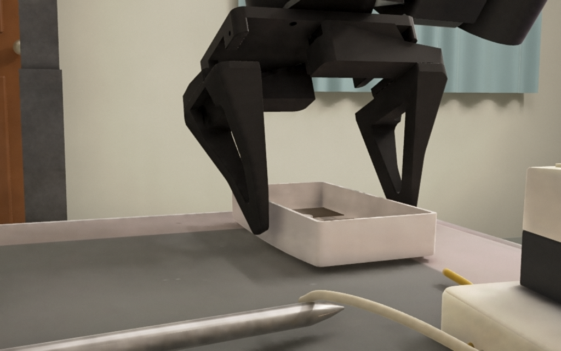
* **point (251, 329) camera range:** 17.9 centimeters
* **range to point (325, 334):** 20.0 centimeters
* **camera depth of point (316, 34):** 32.5 centimeters
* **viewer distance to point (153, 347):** 16.1 centimeters
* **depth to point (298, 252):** 28.8 centimeters
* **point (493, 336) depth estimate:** 17.1 centimeters
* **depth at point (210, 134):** 33.4 centimeters
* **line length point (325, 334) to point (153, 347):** 6.0 centimeters
